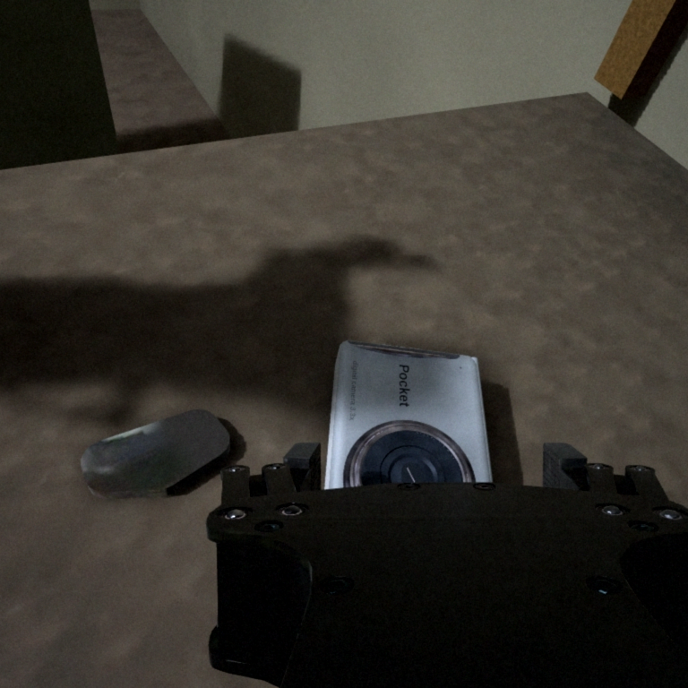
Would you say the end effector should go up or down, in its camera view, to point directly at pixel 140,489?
down
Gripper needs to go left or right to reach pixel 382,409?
left
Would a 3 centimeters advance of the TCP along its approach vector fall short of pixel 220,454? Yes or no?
yes
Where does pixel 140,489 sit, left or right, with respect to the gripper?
left
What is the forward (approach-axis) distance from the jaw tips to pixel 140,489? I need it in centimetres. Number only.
3.2
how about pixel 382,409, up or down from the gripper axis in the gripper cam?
up
